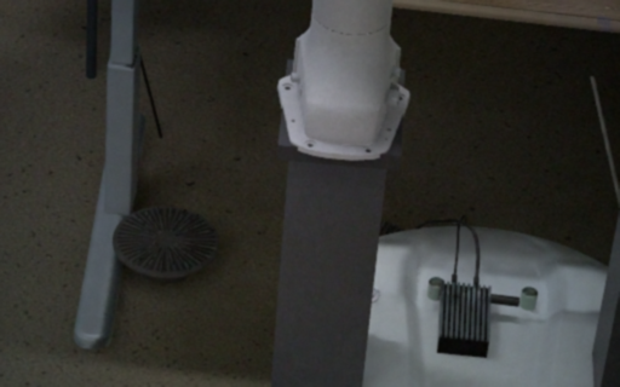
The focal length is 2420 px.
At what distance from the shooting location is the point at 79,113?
15.761 ft

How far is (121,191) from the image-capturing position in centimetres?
447.9

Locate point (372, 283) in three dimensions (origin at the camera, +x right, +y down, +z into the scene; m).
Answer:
(0.092, 0.133, 3.581)

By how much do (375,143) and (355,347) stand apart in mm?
437

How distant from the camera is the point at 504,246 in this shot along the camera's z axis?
4.03 m

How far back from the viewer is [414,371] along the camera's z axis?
378.2cm

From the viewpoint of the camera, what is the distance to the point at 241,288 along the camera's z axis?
14.534 feet

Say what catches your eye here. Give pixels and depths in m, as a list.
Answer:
- dark round disc (158, 244): 4.414 m

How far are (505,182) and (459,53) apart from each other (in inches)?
16.77

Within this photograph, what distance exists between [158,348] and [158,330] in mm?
48

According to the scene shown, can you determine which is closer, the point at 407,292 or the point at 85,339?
the point at 407,292

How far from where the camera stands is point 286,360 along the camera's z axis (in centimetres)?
368.9

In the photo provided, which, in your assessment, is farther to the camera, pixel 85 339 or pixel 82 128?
pixel 82 128

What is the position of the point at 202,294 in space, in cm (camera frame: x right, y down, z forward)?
(-19.5, 18.4, 441.0)

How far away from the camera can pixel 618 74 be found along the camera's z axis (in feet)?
16.50

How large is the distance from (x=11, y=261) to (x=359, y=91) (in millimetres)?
1306

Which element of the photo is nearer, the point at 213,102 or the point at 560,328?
the point at 560,328

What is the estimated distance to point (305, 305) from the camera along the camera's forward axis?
361.5cm
